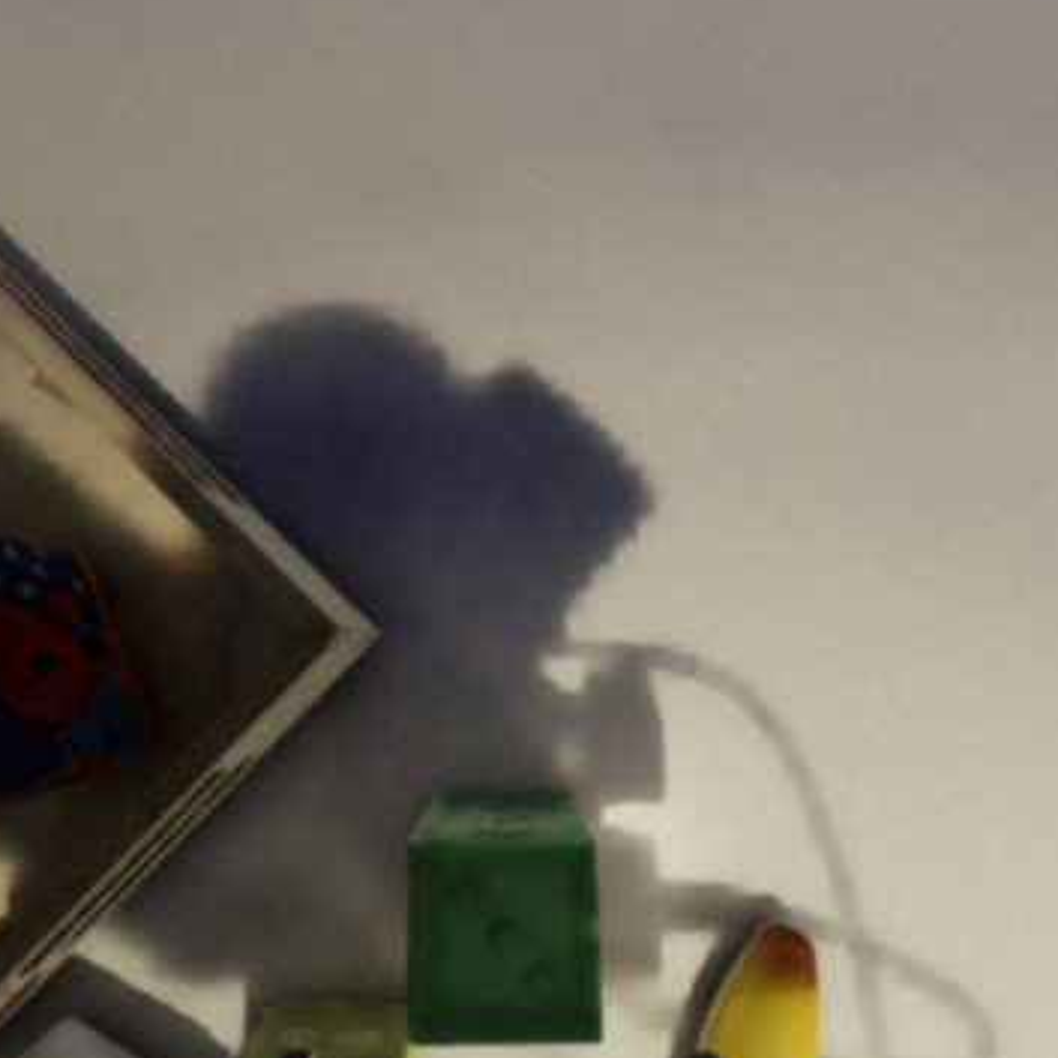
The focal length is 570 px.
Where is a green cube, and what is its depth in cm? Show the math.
Pixel: (487, 855)
Opposite edges: (407, 920), (598, 920)
Size in pixels = 598 - 407 = 191 px
True size: about 5.4 cm
Depth = focal length * true size / size in pixels = 570 * 5.4 / 191 = 16.1 cm
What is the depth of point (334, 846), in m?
0.21
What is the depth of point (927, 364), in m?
0.23
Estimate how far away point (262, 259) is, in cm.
24.1
